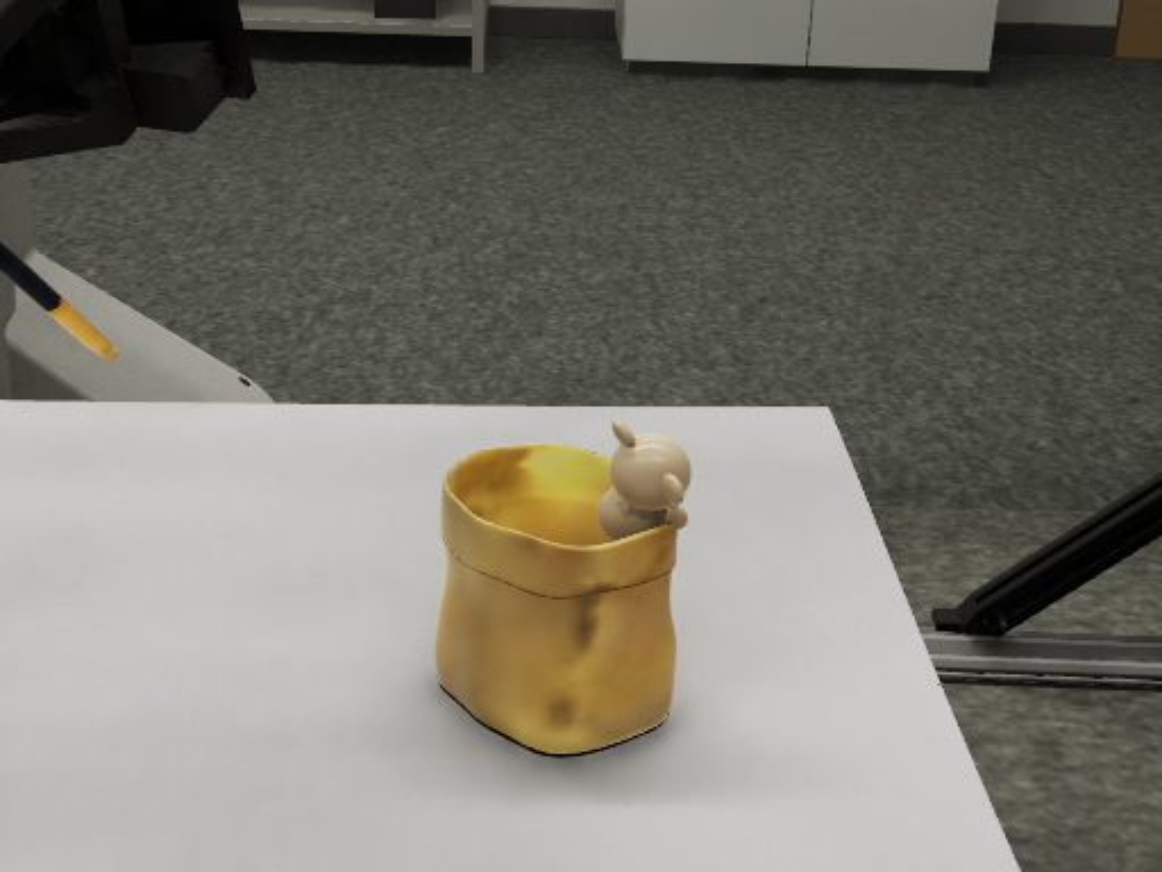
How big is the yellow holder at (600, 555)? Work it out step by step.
Real span ≈ 11.0 cm
Edge pixels: (544, 755), (569, 445)
Span in pixels = √((569 - 544)² + (755 - 445)²) = 311 px
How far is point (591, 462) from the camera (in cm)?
60.5
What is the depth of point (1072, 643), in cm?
181.3
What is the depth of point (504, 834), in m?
0.527
